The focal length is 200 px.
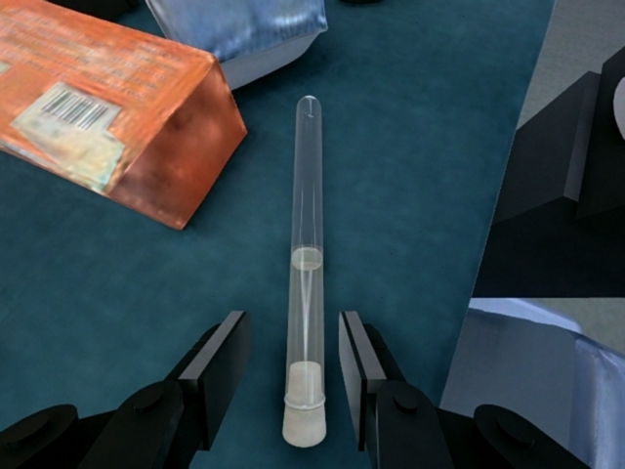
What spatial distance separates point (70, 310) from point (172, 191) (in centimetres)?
9.3

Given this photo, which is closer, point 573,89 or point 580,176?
point 580,176

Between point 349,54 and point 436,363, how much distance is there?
0.246m

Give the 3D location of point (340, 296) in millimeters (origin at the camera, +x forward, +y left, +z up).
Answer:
(120, -16, -37)

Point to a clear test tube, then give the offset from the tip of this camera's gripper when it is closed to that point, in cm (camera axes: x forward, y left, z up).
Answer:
(301, 374), offset (0.6, -0.3, -2.0)

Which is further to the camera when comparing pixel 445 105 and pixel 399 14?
pixel 399 14

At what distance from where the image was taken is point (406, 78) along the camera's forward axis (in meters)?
0.173

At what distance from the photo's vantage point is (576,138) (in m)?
0.156

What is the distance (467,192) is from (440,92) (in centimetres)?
9.4

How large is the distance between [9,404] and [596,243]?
0.393 metres

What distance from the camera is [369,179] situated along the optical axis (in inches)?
5.67

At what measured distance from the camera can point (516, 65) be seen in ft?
0.582

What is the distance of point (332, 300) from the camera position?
0.392 ft

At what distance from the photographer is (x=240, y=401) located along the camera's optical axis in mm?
105

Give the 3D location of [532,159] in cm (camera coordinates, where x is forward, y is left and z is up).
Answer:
(18.9, -20.6, 7.0)

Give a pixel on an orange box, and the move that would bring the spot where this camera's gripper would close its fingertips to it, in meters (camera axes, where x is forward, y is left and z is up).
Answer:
(104, 135), offset (0.006, 0.085, 0.088)

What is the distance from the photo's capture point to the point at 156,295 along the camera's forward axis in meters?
0.121

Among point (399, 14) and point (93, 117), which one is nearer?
point (93, 117)

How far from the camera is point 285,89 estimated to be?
0.170 metres
